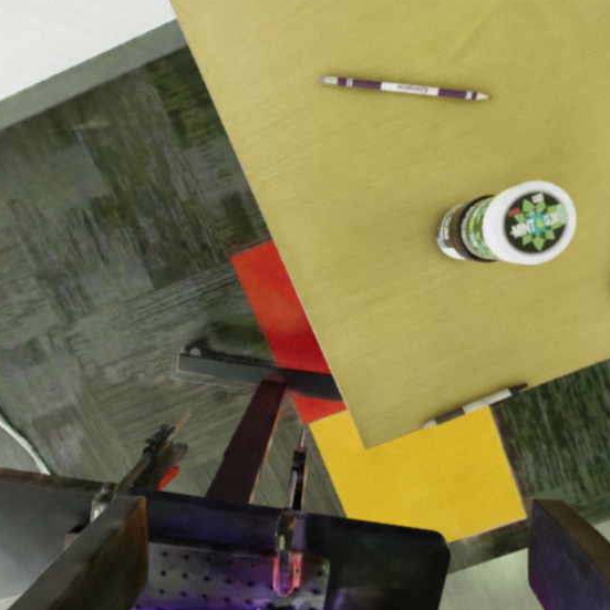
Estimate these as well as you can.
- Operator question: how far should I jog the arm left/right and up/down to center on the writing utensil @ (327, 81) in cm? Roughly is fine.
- 1 cm to the left; 29 cm up.
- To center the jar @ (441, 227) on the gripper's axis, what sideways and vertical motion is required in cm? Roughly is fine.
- 12 cm to the right; 13 cm up.
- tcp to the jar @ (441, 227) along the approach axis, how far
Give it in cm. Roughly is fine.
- Approximately 32 cm.
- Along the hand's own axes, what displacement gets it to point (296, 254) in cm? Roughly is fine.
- 4 cm to the left; 10 cm up; 35 cm forward.
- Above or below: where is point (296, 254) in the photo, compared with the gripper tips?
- Above.
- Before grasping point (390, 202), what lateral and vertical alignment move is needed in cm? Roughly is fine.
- 7 cm to the right; 16 cm up.
